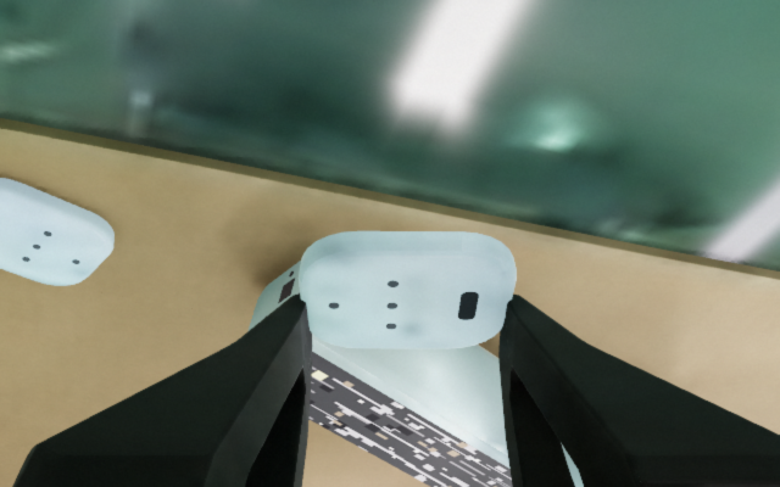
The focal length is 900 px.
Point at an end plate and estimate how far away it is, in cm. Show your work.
Pixel: (360, 297)
Endpoints: (299, 290), (514, 290)
Span in the image = 514 - 299 = 215 px
Actual span ≈ 3.6 cm
Distance = focal length × actual span / span in the image = 900 × 3.6 / 215 = 15.1 cm
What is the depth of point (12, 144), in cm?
19.5
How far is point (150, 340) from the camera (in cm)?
26.3
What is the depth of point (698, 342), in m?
0.263
